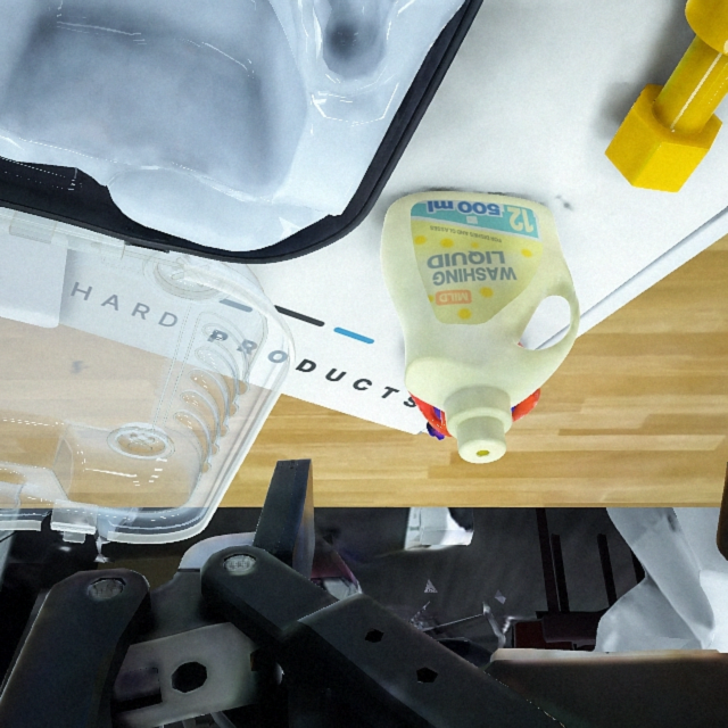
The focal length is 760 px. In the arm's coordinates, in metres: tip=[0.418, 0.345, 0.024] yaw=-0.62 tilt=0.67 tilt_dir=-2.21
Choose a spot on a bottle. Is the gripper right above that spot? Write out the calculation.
Bottle: at (468, 347)
Spot straight below the gripper: (467, 128)
Gap right in the image ≈ -0.003 m
Gap up in the image ≈ -0.023 m
Image right, in the arm's axes = (cos(yaw), sin(yaw)) = (cos(-0.62), sin(-0.62)) = (0.814, -0.581)
Image up, in the arm's axes = (-sin(yaw), cos(yaw)) = (0.581, 0.814)
Move = gap right × image right + gap up × image up = -0.003 × (0.814, -0.581) + (-0.023) × (0.581, 0.814) = (-0.016, -0.017) m
Goal = tip + move = (0.418, 0.345) + (-0.016, -0.017) = (0.402, 0.328) m
Distance to move = √((-0.016)² + (-0.017)²) = 0.023 m
Lined up (within 0.02 m)? 0.023 ≥ 0.02, so no
